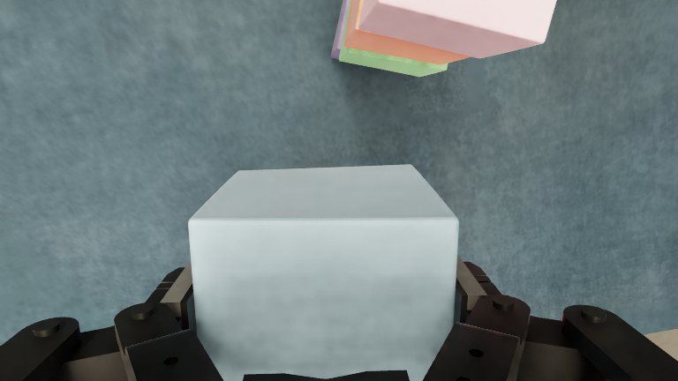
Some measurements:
1. Which of these two is further from the camera: the surface at (282,332), the surface at (41,315)?
The surface at (41,315).
2. Seen from the camera, which is farther off, the surface at (61,154) or the surface at (387,271)?
The surface at (61,154).
3. Distance of the surface at (342,25) from camera < 20 inches?
Yes.
